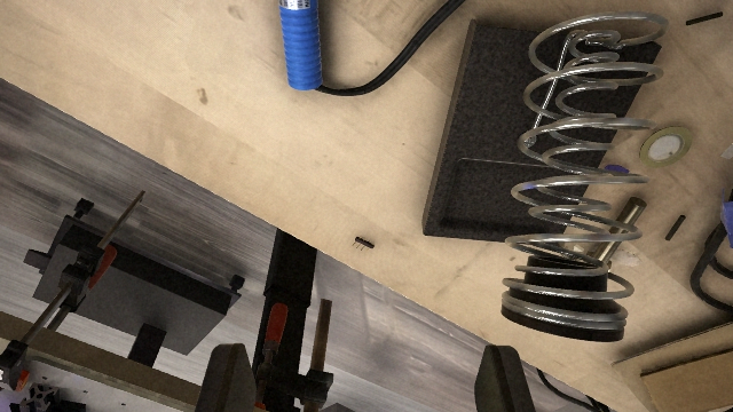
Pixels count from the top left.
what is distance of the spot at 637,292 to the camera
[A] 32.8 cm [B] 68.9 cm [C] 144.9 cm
A
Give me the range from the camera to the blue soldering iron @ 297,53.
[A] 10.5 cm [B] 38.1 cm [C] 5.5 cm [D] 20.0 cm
D
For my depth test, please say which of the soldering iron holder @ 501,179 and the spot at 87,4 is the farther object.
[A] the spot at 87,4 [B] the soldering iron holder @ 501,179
B
